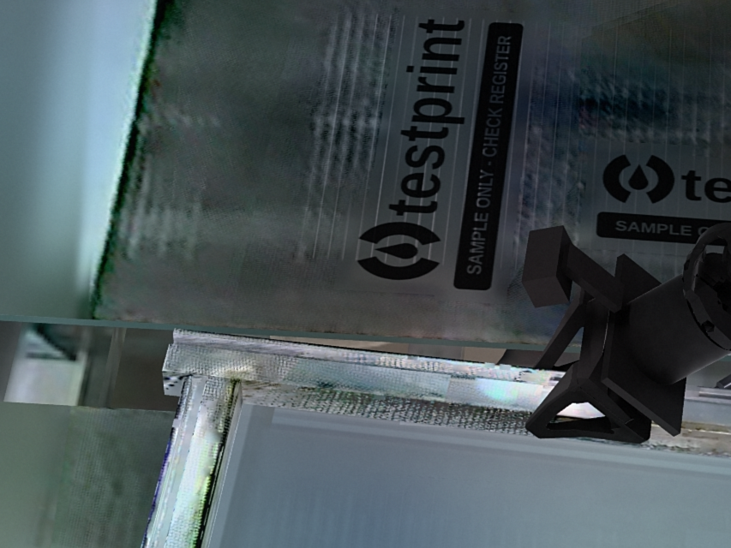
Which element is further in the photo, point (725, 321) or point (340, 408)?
point (340, 408)

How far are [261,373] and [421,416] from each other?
0.345ft

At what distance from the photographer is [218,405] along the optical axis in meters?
1.807

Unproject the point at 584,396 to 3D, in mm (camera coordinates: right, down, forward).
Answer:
(133, 75, 1745)

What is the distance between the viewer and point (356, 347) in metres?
2.838

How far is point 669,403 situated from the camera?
5.738ft

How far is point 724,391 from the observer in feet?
5.947

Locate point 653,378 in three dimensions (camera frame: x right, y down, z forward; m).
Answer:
(0.176, 0.063, 1.744)

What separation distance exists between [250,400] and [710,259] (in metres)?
0.316

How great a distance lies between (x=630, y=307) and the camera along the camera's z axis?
68.88 inches

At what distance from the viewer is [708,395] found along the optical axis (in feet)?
5.953

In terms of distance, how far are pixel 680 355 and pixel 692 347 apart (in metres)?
0.011

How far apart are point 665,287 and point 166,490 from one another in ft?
1.092

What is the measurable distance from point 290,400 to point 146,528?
141mm

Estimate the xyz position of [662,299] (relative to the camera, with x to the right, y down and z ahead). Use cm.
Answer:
(17.9, 1.5, 172.7)

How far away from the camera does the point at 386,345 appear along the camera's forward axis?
282.8 cm

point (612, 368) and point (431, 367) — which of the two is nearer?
point (612, 368)

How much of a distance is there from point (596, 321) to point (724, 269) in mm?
89

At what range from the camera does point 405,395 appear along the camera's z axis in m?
1.811

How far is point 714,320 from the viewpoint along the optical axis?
170.1 centimetres

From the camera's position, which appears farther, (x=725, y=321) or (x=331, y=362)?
(x=331, y=362)
